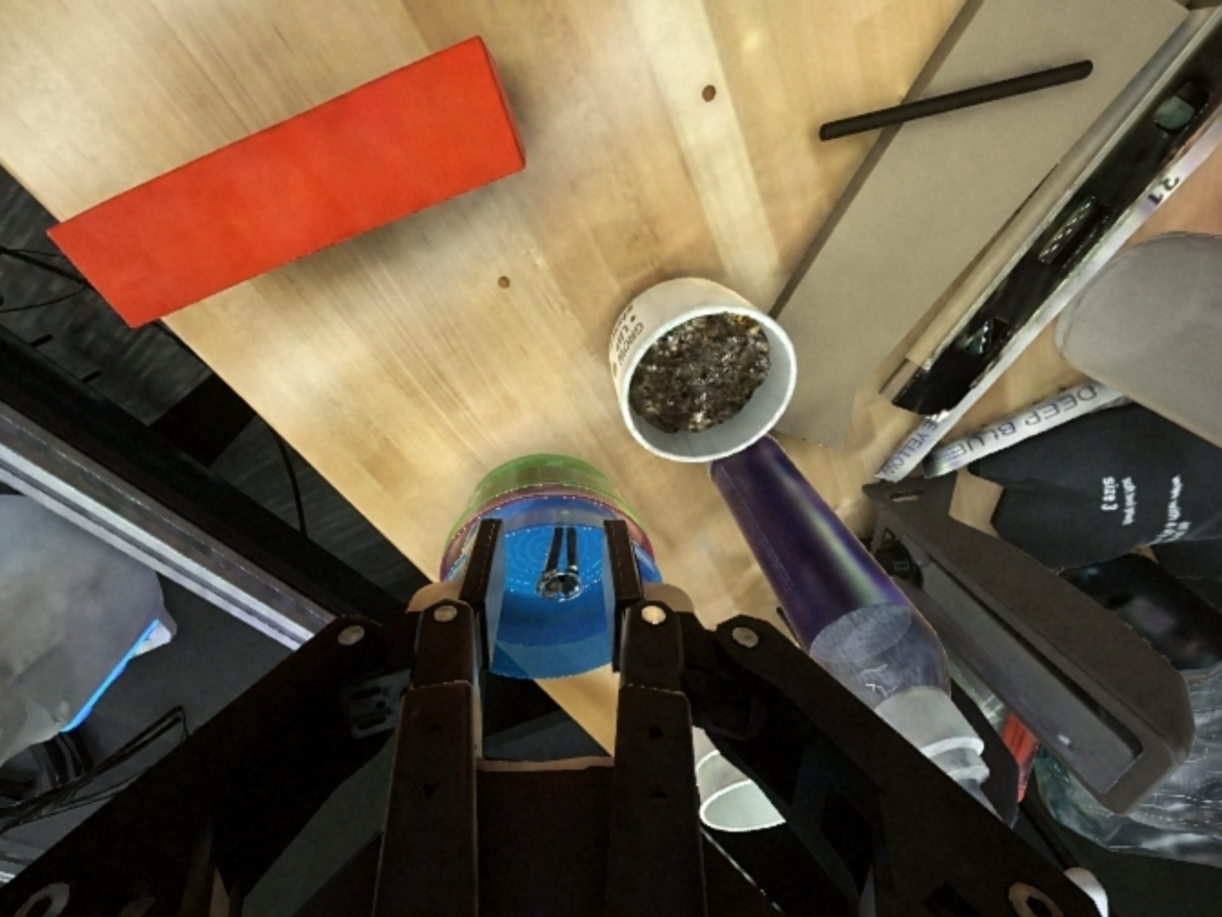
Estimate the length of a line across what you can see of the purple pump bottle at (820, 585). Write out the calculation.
Real size ≈ 4.5 cm
Opposite edges: (785, 615), (865, 549)
Size in pixels = sqrt((865 - 785)^2 + (615 - 549)^2) = 104 px
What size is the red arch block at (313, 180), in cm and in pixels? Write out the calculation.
Real size ≈ 15.0 cm
Opposite edges: (85, 277), (508, 98)
Size in pixels = sqrt((508 - 85)^2 + (277 - 98)^2) = 459 px
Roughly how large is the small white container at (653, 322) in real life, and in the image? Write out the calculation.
Real size ≈ 9.1 cm
Opposite edges: (618, 318), (770, 427)
Size in pixels = sqrt((770 - 618)^2 + (427 - 318)^2) = 187 px
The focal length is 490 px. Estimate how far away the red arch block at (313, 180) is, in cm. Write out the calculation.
Distance = focal length * real size / size in pixels = 490 * 15.0 / 459 = 16.0 cm
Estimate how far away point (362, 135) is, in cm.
14.7
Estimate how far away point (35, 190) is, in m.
0.214
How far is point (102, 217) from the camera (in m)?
0.154
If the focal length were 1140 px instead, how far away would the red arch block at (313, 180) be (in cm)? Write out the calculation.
Distance = focal length * real size / size in pixels = 1140 * 15.0 / 459 = 37.3 cm
